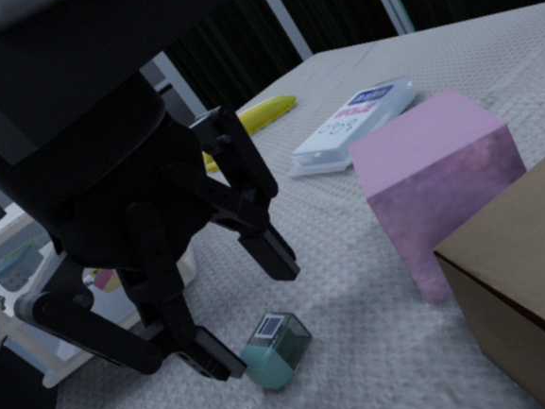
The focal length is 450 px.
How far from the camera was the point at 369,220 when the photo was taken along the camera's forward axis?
31.7 centimetres

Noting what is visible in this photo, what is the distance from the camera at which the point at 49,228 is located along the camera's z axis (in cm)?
18.8

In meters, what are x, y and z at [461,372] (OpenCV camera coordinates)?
(0.080, 0.071, 0.185)

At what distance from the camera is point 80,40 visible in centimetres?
12.6

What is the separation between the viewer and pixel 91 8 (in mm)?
129

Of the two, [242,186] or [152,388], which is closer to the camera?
[242,186]

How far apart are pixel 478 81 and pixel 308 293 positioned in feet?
0.830

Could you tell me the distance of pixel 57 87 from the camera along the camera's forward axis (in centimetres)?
12.0

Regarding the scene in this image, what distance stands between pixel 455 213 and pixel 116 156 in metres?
0.147

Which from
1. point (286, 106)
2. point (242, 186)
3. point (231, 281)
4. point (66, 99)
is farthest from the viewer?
point (286, 106)

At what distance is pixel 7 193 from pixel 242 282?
0.666 feet

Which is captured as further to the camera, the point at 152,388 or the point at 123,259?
the point at 152,388

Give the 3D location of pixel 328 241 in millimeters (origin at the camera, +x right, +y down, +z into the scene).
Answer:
(41, 27, 328)

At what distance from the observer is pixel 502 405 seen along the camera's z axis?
0.165 m

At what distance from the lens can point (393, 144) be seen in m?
0.226

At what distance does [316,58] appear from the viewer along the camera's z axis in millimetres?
912
